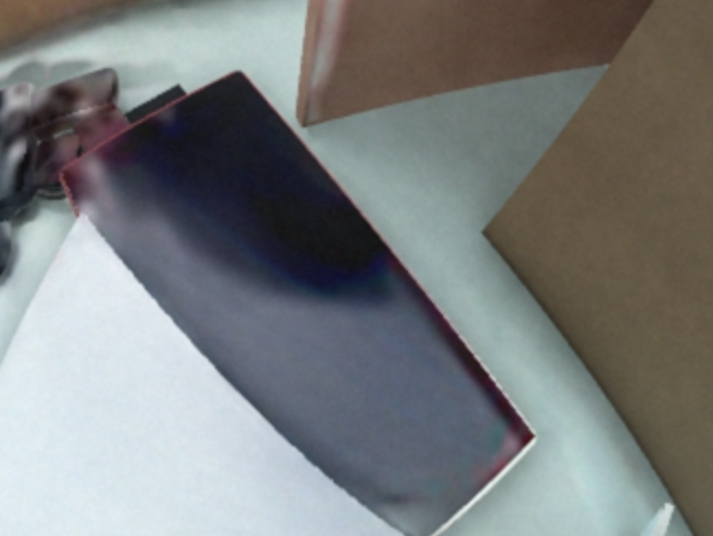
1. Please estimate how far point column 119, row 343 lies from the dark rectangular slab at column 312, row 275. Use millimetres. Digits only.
57
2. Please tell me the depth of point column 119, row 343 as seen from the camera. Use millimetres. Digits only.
104
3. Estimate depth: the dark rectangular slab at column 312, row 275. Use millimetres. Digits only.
123
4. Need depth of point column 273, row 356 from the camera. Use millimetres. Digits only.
114
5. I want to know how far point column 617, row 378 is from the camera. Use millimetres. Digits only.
125
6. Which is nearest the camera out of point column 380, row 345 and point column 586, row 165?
point column 586, row 165
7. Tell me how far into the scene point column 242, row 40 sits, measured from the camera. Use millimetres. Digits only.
160
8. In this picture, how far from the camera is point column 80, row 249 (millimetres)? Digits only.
109
